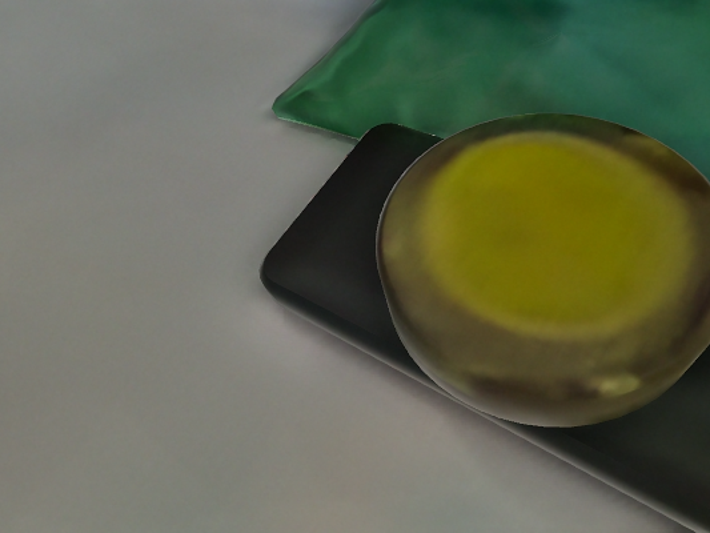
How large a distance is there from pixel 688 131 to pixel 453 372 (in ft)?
0.304

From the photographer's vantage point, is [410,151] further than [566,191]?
Yes

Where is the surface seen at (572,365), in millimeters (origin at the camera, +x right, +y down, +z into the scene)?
(38, 17, 90)

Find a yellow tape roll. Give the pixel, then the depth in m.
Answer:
(582, 299), 0.097 m

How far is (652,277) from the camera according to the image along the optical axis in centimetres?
9.6

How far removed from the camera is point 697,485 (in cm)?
9.4

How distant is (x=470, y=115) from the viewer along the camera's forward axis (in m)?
0.158

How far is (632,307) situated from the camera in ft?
0.308

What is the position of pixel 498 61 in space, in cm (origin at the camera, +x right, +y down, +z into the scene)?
(4.4, -6.2, 16.0)

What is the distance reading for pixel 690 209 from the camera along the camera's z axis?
0.102m

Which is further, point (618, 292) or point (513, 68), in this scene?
point (513, 68)

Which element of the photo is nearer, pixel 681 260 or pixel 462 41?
pixel 681 260

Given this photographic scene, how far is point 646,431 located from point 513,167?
0.060 metres

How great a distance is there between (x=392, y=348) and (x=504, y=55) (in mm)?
99

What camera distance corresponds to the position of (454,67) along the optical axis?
16.2 centimetres

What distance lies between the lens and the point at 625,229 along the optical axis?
0.103 meters

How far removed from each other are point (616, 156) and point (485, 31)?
0.073 meters

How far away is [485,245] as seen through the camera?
0.351ft
